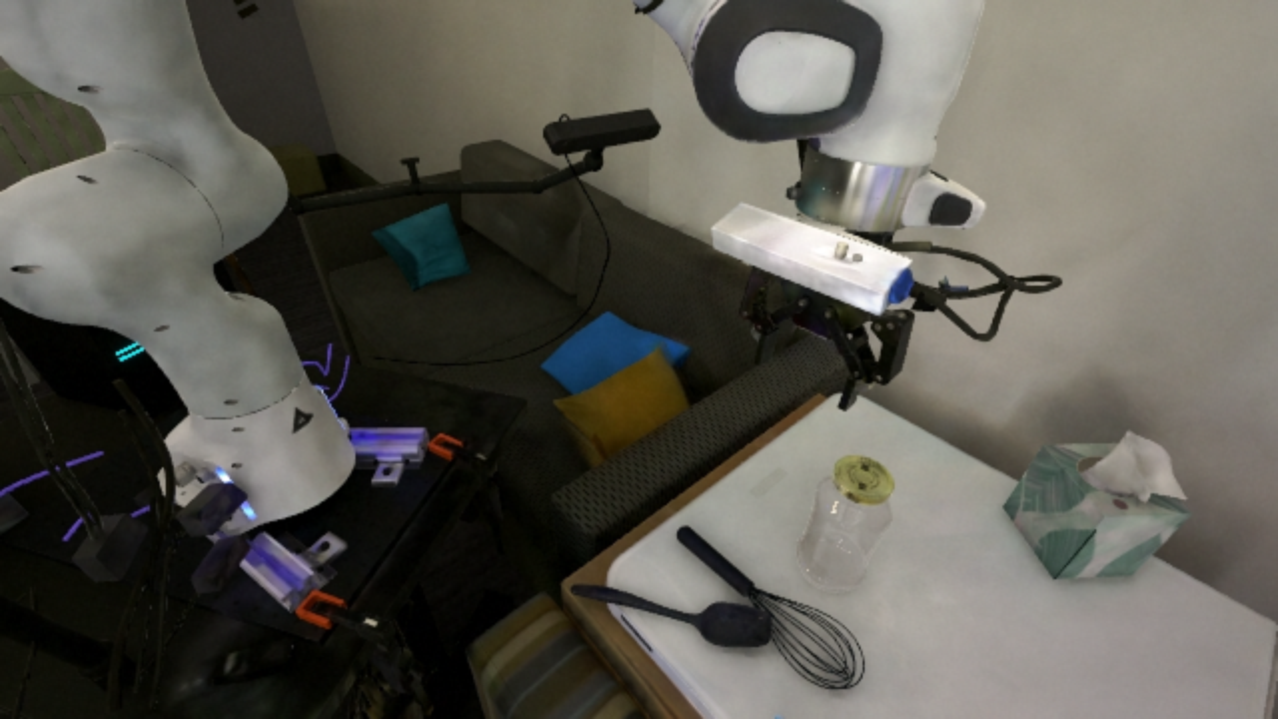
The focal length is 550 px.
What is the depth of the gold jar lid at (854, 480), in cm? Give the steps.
Actual span ≈ 6.9 cm
Endpoints: (833, 480), (894, 480)
Span in the image = 894 − 833 = 61 px
Distance = focal length × actual span ÷ span in the image = 550 × 6.9 ÷ 61 = 62.2 cm
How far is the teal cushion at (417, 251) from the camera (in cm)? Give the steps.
Actual span ≈ 22.1 cm
Endpoints: (393, 260), (459, 237)
Span in the image = √((459 − 393)² + (260 − 237)²) = 70 px
Distance = focal length × actual span ÷ span in the image = 550 × 22.1 ÷ 70 = 173.6 cm
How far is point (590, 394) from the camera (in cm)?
114.1
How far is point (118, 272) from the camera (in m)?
0.401
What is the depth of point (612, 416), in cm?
110.4
